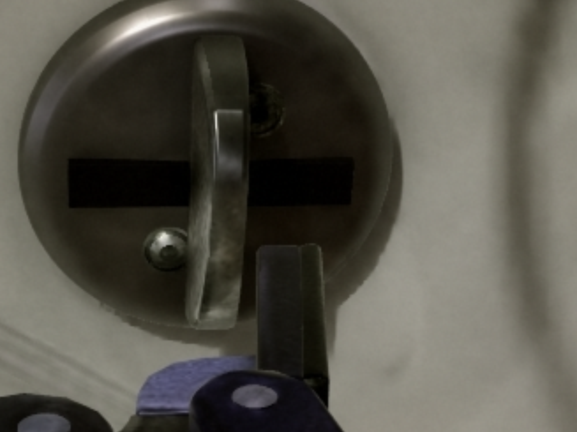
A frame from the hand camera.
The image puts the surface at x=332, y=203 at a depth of 8.9 in.
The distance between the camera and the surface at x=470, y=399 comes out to 10.4 in.
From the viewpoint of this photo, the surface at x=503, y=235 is 9.7 in away.
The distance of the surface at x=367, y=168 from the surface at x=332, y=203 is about 0.3 in.
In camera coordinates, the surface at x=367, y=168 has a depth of 8.9 in.
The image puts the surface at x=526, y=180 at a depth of 9.5 in.
